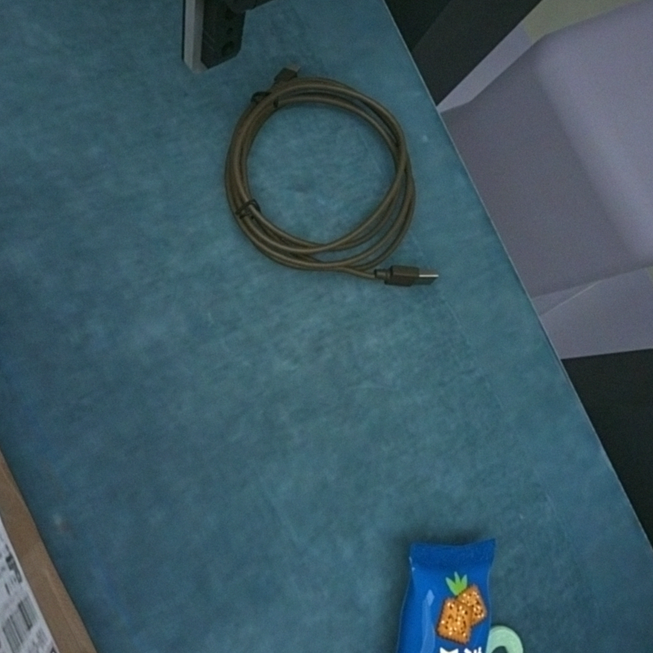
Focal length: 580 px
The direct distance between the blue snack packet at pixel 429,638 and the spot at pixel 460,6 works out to 0.474 m.
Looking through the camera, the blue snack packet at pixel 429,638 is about 0.292 m away.
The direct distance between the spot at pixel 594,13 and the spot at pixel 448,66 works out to 1.135 m.
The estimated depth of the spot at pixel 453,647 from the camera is 0.293 m.
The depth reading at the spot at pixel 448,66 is 0.621 m.
